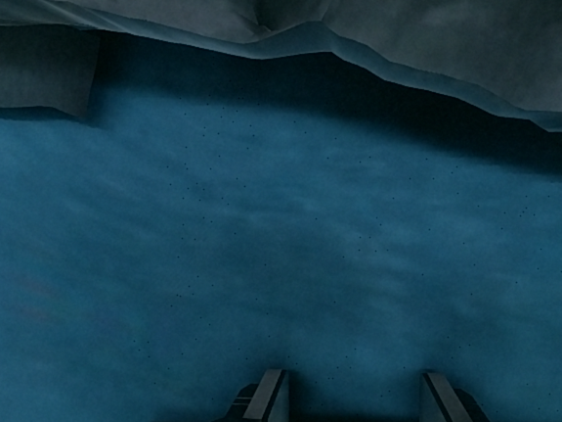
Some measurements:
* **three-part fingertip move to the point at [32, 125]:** left by 11.1 centimeters / up by 9.2 centimeters / forward by 0.6 centimeters
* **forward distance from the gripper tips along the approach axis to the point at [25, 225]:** 0.7 centimeters
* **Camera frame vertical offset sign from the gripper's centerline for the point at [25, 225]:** up
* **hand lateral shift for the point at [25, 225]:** left by 11.5 centimeters
